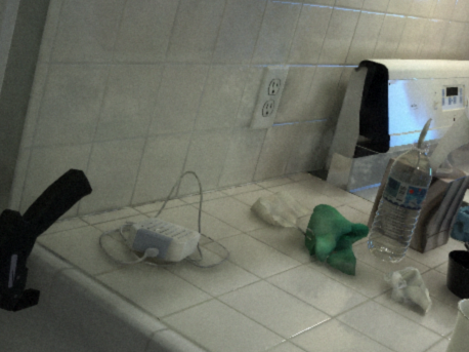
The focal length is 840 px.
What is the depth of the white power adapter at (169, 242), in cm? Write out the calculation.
Actual size ≈ 9.4 cm
Endpoints: (130, 229), (194, 251)
Size in the image = sqrt((194 - 130)^2 + (251 - 229)^2) = 68 px
Depth = focal length * actual size / size in the image = 840 * 9.4 / 68 = 116.1 cm
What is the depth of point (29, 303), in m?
1.006
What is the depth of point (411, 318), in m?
1.133
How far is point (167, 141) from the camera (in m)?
1.279
